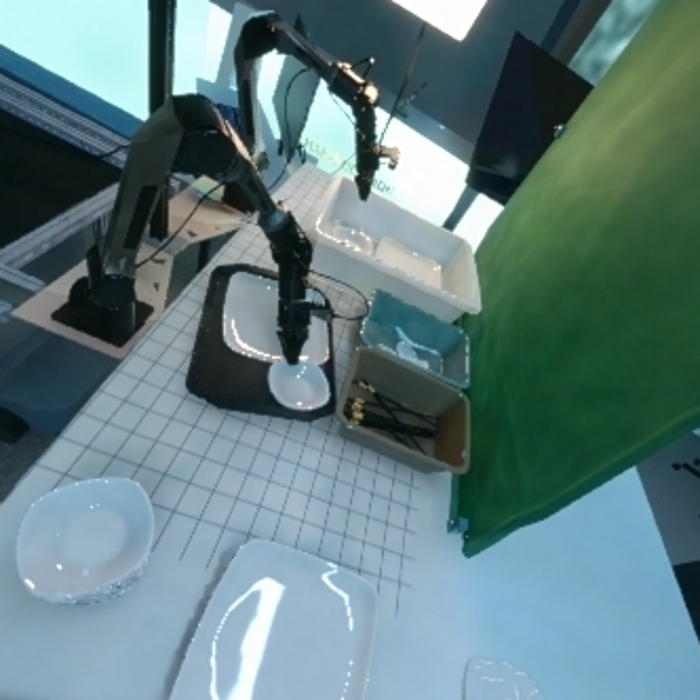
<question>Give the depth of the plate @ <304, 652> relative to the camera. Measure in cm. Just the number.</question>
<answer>50.4</answer>
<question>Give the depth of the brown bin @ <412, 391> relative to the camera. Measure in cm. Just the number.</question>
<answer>89.0</answer>
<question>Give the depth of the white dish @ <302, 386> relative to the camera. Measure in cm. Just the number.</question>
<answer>80.5</answer>
